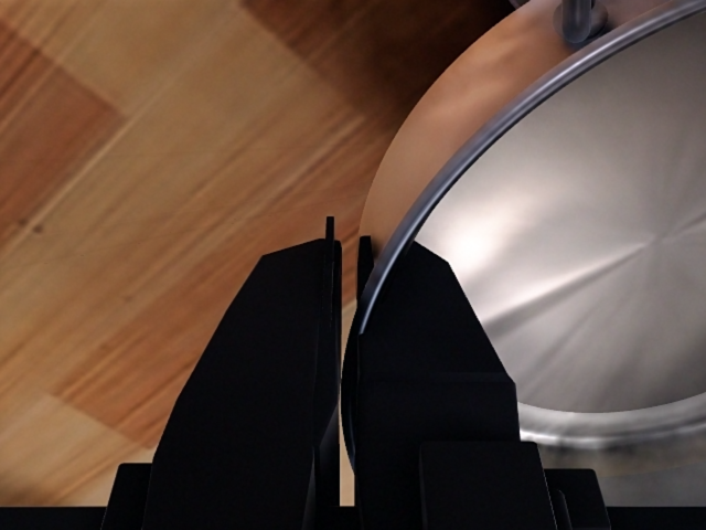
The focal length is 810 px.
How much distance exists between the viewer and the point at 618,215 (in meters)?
0.118

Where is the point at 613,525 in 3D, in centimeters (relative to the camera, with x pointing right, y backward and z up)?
(2.4, -7.5, -2.4)

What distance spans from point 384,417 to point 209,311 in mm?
105

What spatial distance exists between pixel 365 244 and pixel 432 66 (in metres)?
0.054

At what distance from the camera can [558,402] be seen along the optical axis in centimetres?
14.2

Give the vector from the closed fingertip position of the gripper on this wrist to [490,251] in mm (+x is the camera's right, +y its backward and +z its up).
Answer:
(20, -9, 6)

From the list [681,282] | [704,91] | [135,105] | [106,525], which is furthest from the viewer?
[135,105]

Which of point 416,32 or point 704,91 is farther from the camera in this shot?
point 416,32

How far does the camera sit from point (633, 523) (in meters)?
0.075

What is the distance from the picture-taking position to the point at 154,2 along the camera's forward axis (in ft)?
0.445

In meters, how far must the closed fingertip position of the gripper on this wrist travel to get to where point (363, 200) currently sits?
0.053

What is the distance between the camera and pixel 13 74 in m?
0.143

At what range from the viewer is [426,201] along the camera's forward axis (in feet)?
0.256

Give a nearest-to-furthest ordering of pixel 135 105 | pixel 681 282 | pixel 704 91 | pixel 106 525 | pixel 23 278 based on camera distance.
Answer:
pixel 106 525
pixel 704 91
pixel 681 282
pixel 135 105
pixel 23 278

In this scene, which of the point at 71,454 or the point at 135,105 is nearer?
the point at 135,105

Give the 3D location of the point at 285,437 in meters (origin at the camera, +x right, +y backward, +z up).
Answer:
(-0.006, -0.073, -0.016)

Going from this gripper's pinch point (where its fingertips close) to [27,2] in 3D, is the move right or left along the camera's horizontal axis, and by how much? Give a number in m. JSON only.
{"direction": "left", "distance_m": 0.055}

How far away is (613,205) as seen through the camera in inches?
4.60

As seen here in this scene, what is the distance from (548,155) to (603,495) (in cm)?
6.5

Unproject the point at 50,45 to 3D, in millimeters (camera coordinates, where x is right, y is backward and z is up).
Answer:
(-52, -140, 38)

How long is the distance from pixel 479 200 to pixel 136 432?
0.126 meters

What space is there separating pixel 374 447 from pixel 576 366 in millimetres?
70

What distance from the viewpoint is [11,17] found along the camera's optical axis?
0.137 metres

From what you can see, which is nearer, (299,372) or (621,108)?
(299,372)

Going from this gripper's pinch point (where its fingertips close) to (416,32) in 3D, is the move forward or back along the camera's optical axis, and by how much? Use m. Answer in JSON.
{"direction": "forward", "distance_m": 0.029}

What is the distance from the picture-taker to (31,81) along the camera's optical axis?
144 millimetres

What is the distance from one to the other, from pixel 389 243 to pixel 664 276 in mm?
63
